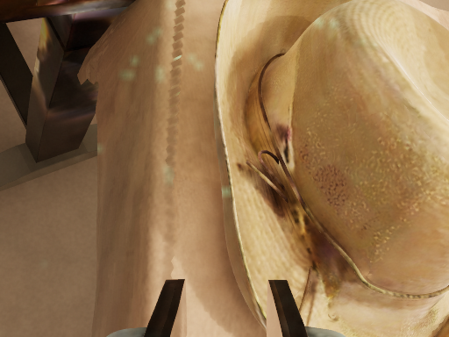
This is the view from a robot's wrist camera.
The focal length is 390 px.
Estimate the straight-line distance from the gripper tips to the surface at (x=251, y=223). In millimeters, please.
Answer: approx. 106 mm
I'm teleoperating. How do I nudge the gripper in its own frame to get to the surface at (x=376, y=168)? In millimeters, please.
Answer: 80 mm right, 36 mm up, 75 mm forward
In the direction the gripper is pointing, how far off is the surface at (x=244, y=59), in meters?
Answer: approx. 0.163 m
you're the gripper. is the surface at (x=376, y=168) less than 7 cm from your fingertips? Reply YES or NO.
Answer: NO
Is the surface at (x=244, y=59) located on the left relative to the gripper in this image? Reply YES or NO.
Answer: NO
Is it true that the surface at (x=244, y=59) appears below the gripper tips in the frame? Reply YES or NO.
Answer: NO
